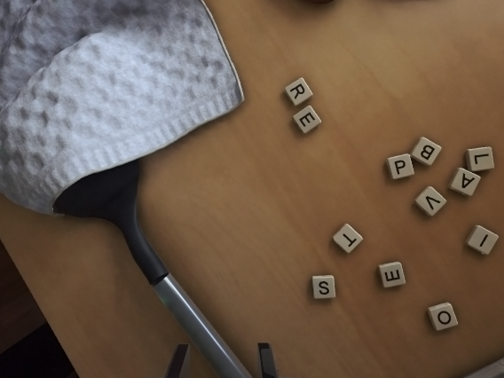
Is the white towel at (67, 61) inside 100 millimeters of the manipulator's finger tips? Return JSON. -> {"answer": false}
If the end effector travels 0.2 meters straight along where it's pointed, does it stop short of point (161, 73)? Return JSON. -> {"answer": false}
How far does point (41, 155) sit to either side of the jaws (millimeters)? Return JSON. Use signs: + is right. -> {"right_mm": -141}
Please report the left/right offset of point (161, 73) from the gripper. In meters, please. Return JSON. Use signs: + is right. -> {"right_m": -0.061}
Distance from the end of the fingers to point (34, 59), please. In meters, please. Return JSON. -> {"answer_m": 0.291}
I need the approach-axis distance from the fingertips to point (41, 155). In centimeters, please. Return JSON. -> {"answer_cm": 6.6}
